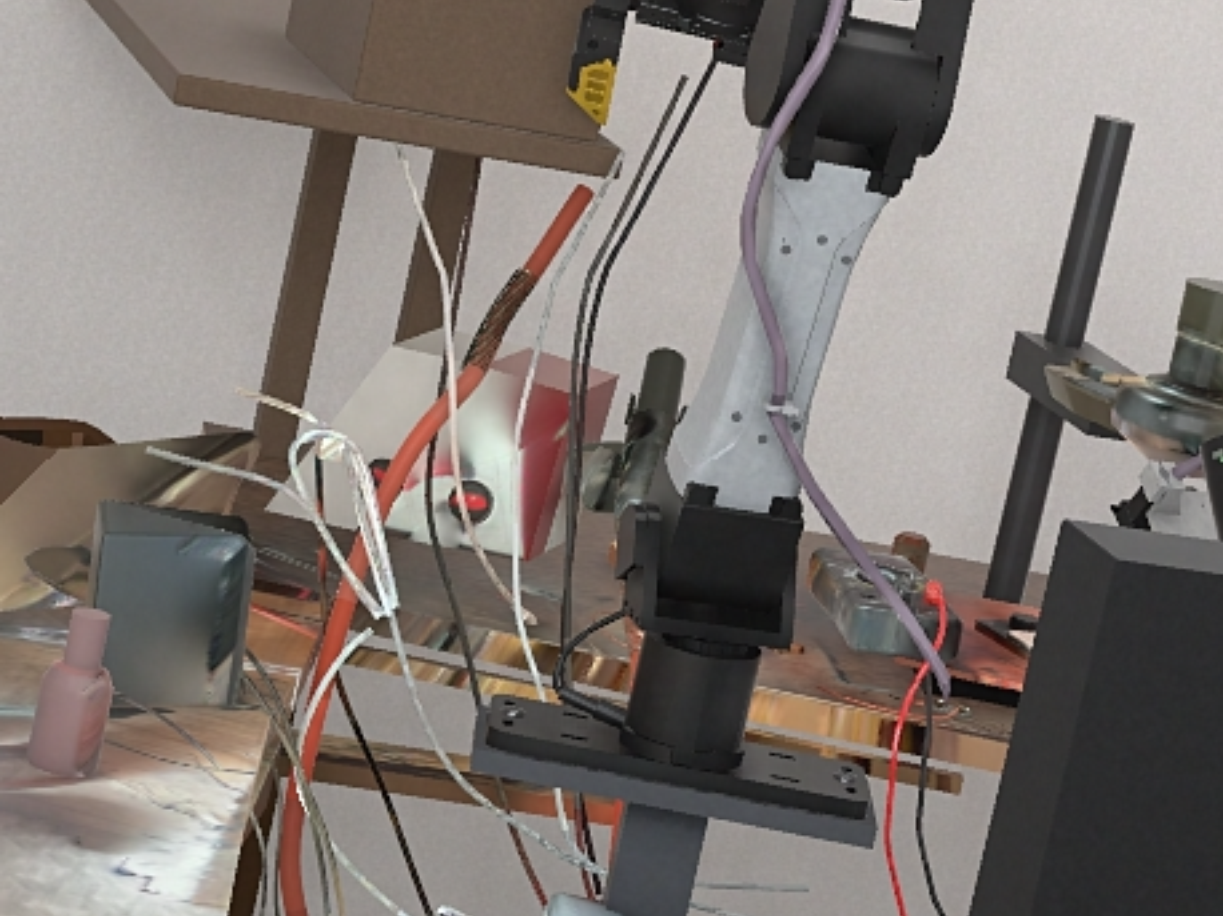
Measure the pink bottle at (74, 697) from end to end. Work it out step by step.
Real span: about 7.8 cm
Edges: (59, 774), (92, 609)
Apparent span = sqrt((92 - 59)^2 + (774 - 609)^2) = 168 px
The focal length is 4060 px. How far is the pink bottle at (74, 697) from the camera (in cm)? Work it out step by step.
Distance = focal length * real span / apparent span = 4060 * 7.8 / 168 = 188.5 cm
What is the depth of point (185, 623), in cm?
203.3
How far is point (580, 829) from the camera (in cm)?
226.5
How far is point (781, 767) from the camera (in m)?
2.106
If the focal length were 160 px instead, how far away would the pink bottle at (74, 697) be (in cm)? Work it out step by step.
Distance = focal length * real span / apparent span = 160 * 7.8 / 168 = 7.4 cm
